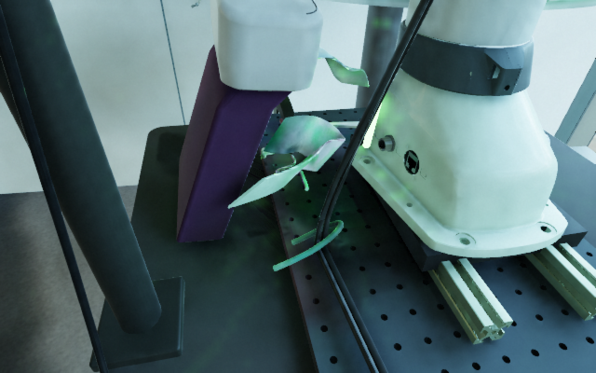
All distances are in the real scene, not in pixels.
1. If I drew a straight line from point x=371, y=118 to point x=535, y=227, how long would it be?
around 17.5 cm
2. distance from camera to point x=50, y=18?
around 15.4 cm
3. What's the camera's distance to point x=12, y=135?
around 159.0 cm
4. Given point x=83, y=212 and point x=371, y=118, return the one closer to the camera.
point x=83, y=212
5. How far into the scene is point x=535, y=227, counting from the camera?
around 32.0 cm
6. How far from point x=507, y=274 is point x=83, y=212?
around 34.7 cm
